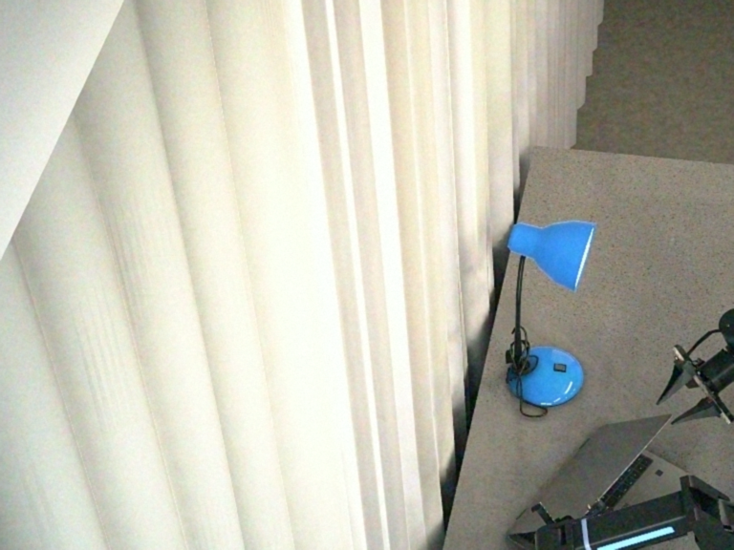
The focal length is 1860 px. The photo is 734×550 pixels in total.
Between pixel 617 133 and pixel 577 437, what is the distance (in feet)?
6.160

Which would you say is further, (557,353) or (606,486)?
(557,353)

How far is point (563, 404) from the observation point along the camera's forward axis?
137.74 inches

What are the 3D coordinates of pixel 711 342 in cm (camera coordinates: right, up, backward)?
(66.2, -13.0, -357.7)

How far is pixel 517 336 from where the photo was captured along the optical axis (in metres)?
3.459

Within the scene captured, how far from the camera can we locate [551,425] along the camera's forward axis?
3.466 meters

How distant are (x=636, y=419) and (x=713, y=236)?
0.579 m

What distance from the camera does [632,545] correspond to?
9.414 ft

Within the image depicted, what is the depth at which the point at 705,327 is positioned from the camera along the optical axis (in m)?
3.603

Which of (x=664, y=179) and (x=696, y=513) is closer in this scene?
(x=696, y=513)

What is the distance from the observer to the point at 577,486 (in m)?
3.255

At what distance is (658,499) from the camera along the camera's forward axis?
2.854 m

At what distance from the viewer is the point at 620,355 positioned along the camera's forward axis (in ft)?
11.713

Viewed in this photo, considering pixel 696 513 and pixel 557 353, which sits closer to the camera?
pixel 696 513

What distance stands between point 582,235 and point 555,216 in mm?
595

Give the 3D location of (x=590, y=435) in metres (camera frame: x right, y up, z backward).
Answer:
(0.413, -0.298, -3.444)

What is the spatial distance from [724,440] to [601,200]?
0.660 m

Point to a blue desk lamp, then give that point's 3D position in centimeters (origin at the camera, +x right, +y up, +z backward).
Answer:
(553, 258), at (32.7, 2.9, -325.4)
